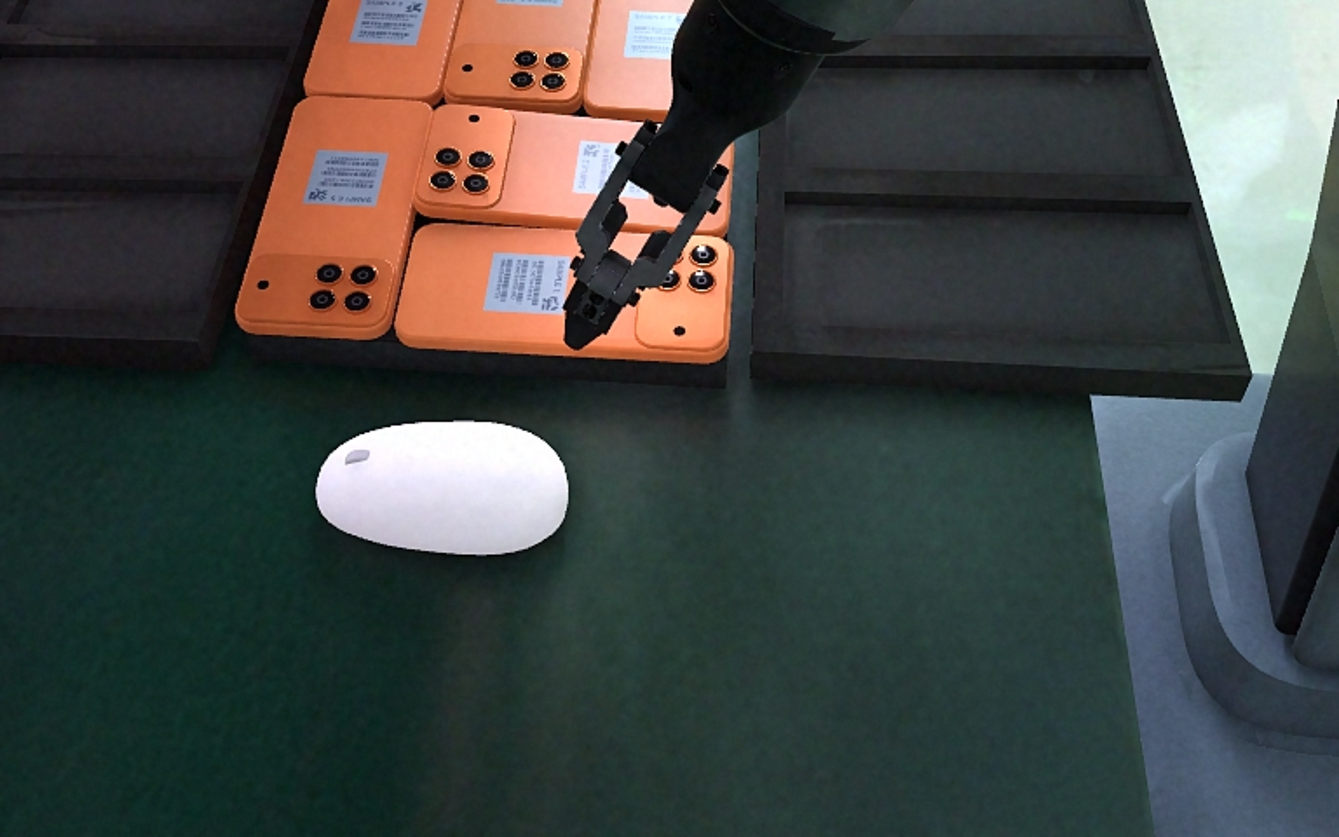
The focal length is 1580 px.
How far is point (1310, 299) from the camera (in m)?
1.056
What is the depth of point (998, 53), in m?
0.909
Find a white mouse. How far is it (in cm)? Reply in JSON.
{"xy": [504, 501], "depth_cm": 69.3}
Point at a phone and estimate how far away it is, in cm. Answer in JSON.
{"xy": [309, 257], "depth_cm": 78.9}
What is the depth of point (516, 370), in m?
0.781
